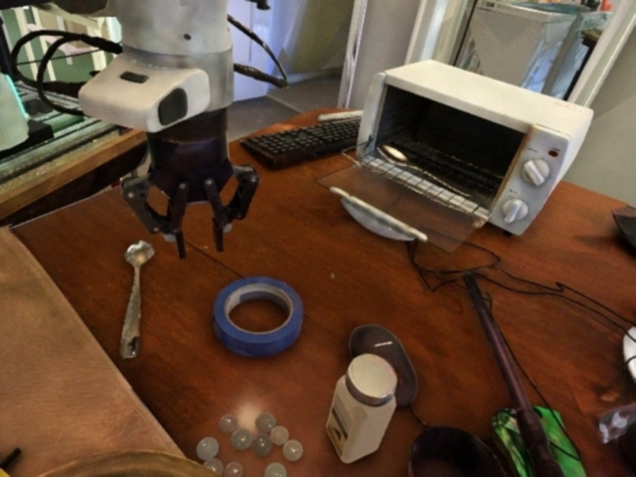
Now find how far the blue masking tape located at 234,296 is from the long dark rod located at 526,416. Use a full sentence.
The straight-line distance between the long dark rod located at 526,416 and the blue masking tape located at 234,296 is 350 mm.
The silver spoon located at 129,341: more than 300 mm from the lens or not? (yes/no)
Yes
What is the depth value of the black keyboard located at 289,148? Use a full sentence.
The distance from the camera to the black keyboard located at 289,148 is 841 mm.
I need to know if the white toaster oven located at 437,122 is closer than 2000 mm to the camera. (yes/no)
Yes
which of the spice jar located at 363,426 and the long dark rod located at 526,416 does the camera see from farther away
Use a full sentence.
Between the spice jar located at 363,426 and the long dark rod located at 526,416, the object deeper in the scene is the long dark rod.
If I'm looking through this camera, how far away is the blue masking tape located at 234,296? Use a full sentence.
The depth at the blue masking tape located at 234,296 is 497 mm.
